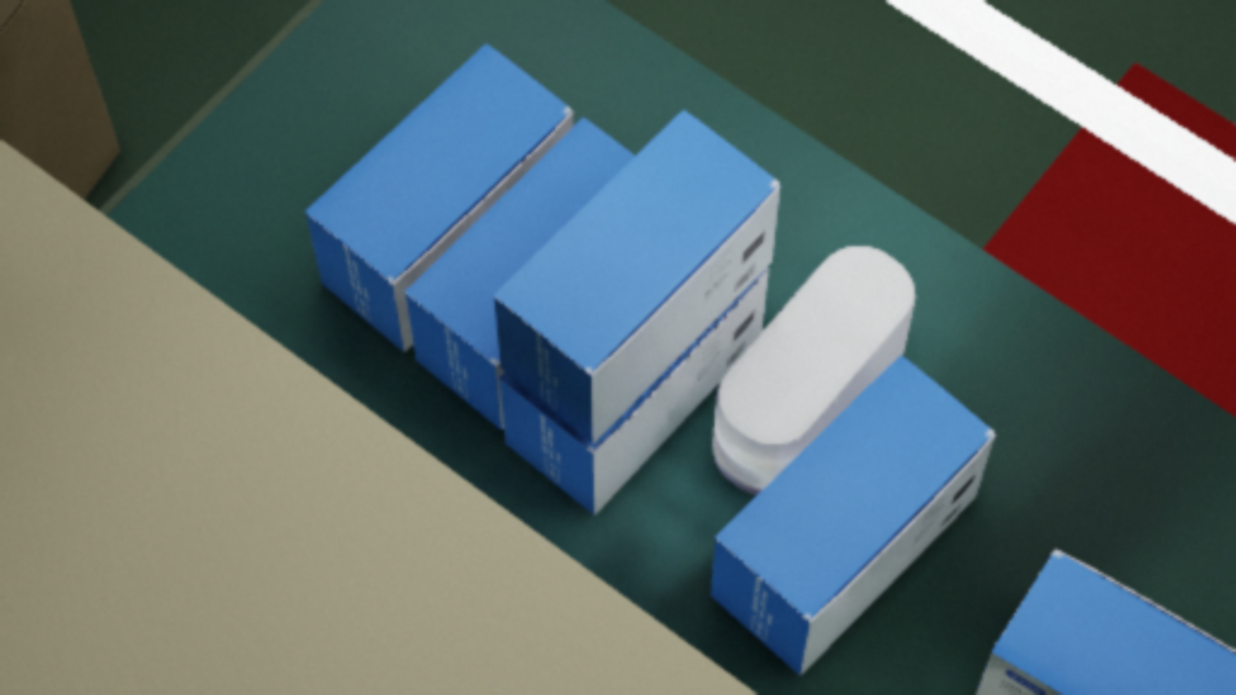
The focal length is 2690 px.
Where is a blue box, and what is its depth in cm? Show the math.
Position in the image: (805, 541)
Edge pixels: (741, 622), (960, 403)
Size in the image = sqrt((960 - 741)**2 + (622 - 403)**2) = 310 px
True size ~ 20.6 cm
Distance from the camera = focal length * true size / size in the image = 2690 * 20.6 / 310 = 178.8 cm
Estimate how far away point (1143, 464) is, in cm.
185.4
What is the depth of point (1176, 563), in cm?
182.3
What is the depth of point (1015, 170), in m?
2.813
